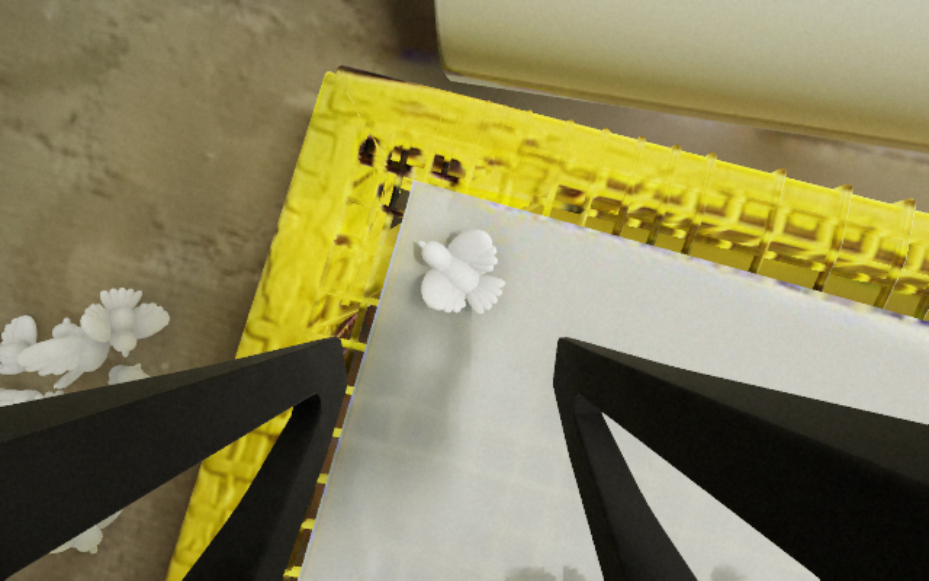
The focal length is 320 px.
I need the approach-axis distance from the fingertips to the point at (547,10). Measure in cm. No need to be exact. Answer in JSON. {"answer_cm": 6}
How big is the gap between the gripper tips and the point at (426,405)? Measure in cm. No need to be exact. Answer in JSON. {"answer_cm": 5}
Give me the fingertip distance to the point at (926,238). Measure in cm. No need to be exact. Answer in JSON. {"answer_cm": 17}
how far is the point at (547,10) off the gripper centerline, left or right? Measure in cm. No need to be exact. Answer in JSON. Count right as positive. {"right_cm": 3}
